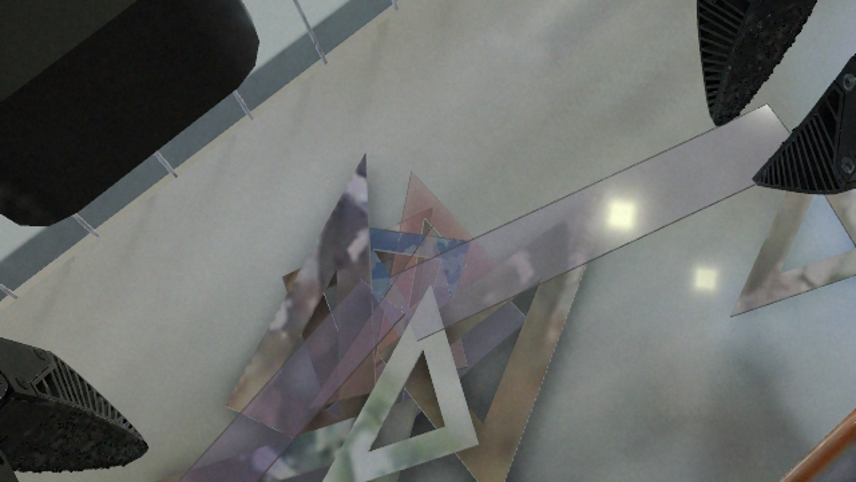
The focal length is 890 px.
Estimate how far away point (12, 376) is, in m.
0.25
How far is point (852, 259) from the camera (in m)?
0.36
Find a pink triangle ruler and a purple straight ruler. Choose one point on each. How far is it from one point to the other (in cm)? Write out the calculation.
Pink triangle ruler: pixel (435, 212), depth ≈ 41.3 cm
Purple straight ruler: pixel (327, 355), depth ≈ 37.9 cm
Offset across the image ≈ 7.8 cm
Depth offset = 41.3 - 37.9 = 3.4 cm
Distance = sqrt(offset across the image^2 + depth offset^2) = sqrt(7.8^2 + 3.4^2) = 8.5 cm
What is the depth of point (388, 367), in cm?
36.5
